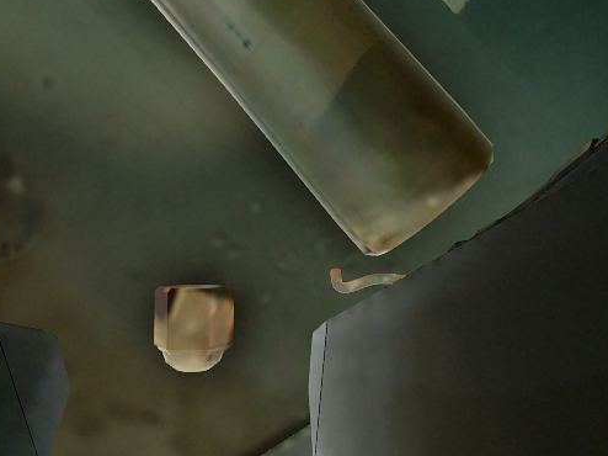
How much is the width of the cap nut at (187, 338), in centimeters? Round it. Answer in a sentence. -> Side to side, the width of the cap nut at (187, 338) is about 2 cm.
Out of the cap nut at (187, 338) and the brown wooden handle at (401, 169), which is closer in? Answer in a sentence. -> Looking at the cap nut at (187, 338) and the brown wooden handle at (401, 169), the camera sits closer to the brown wooden handle.
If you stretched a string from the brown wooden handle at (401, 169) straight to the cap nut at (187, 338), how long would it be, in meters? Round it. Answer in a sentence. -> The straight-line distance between the brown wooden handle at (401, 169) and the cap nut at (187, 338) is 0.06 m.
